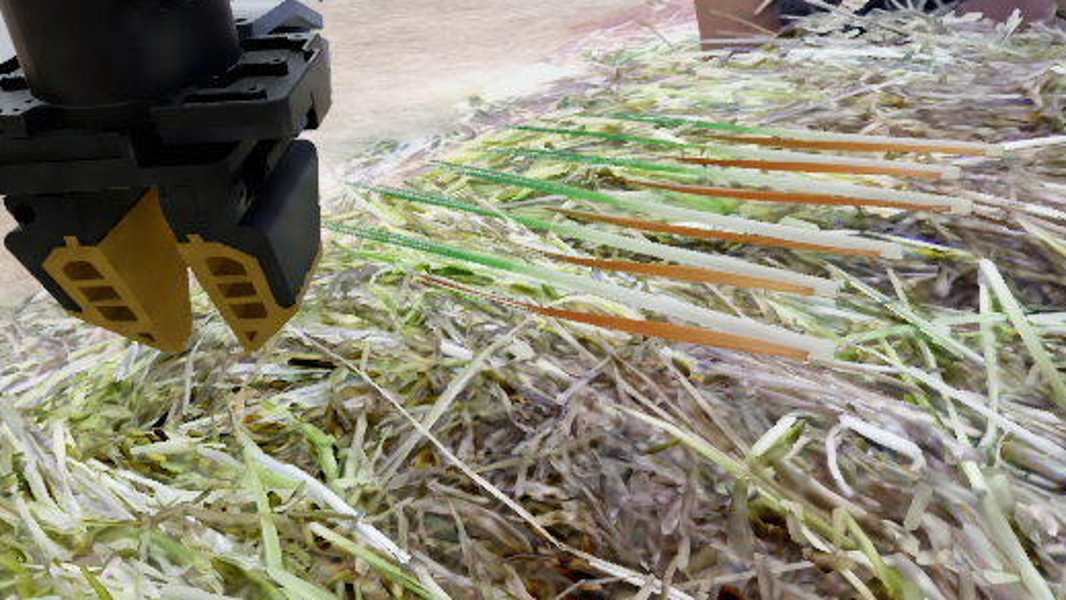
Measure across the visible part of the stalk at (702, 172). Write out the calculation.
True span ≈ 39.8 cm
Edge pixels: (509, 148), (973, 206)
Span in pixels = √((973 - 509)² + (206 - 148)²) = 468 px
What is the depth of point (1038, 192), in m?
0.59
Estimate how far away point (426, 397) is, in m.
0.46
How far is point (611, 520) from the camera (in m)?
0.35
